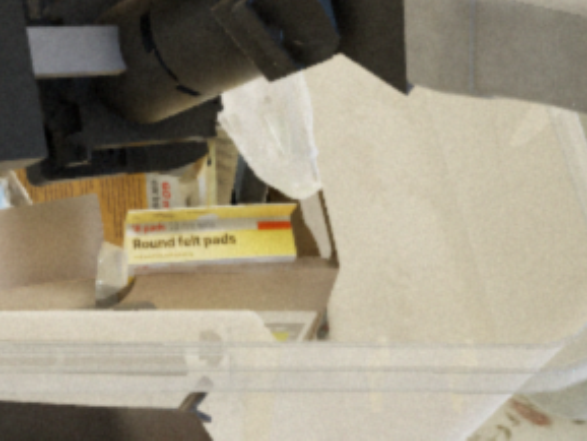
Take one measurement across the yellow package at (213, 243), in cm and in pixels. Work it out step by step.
True size ≈ 8.1 cm
Edge pixels: (124, 249), (294, 239)
Size in pixels = √((294 − 124)² + (249 − 239)²) = 170 px
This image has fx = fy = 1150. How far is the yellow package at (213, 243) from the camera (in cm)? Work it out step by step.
Depth = focal length × true size / size in pixels = 1150 × 8.1 / 170 = 54.8 cm
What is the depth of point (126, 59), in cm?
49.8
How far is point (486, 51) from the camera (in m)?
0.371
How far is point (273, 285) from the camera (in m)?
0.555
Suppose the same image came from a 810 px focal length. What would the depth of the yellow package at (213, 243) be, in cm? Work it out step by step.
Depth = focal length × true size / size in pixels = 810 × 8.1 / 170 = 38.6 cm
